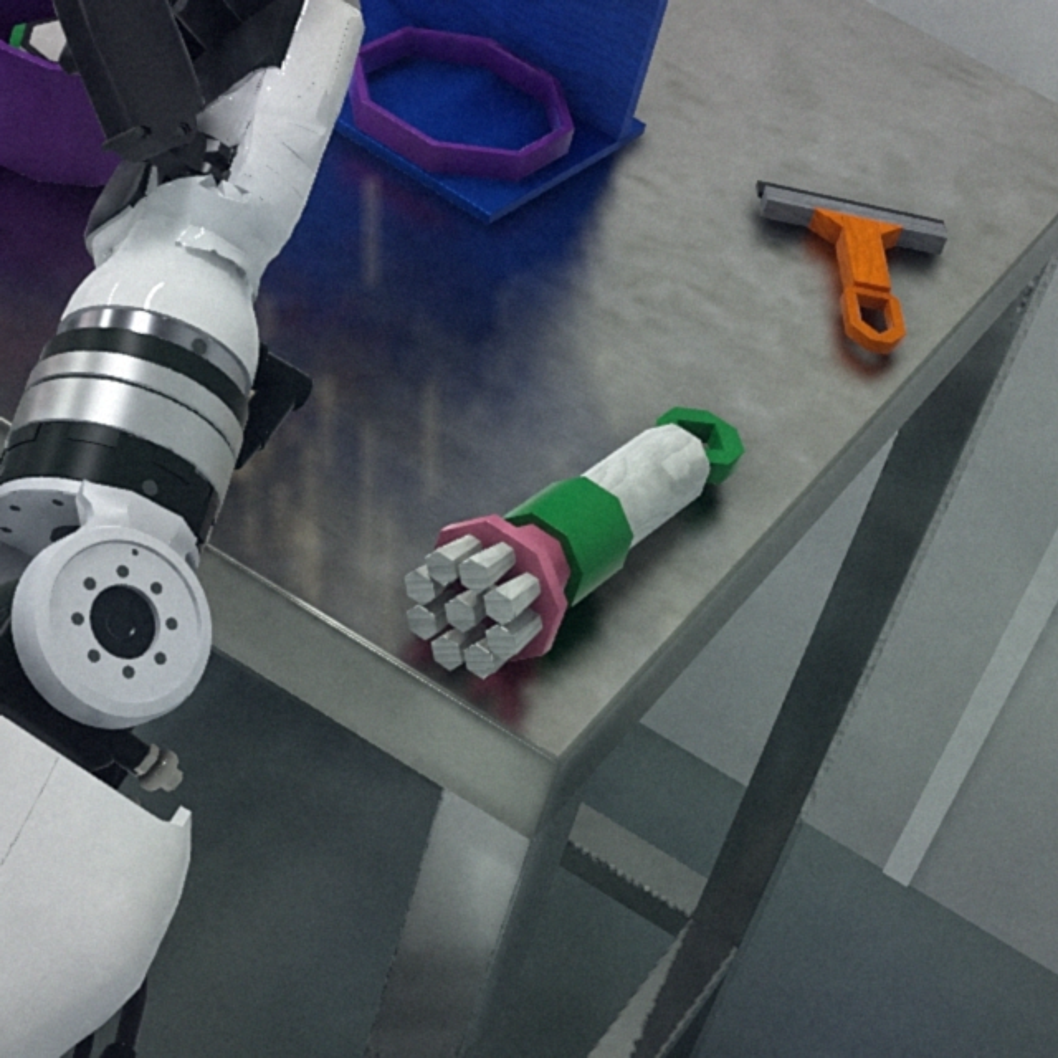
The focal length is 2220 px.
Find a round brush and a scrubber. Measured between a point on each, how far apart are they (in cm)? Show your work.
Round brush: pixel (513, 569), depth: about 65.1 cm
Scrubber: pixel (614, 488), depth: about 70.0 cm
Gap across the image: about 3.5 cm
Depth gap = 70.0 - 65.1 = 4.9 cm
Distance = sqrt(gap across the image^2 + depth gap^2) = sqrt(3.5^2 + 4.9^2) = 6.0 cm
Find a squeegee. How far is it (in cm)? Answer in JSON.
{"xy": [832, 217], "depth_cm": 89.8}
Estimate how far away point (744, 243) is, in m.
0.885
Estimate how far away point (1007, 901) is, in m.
1.655
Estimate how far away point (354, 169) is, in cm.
83.7
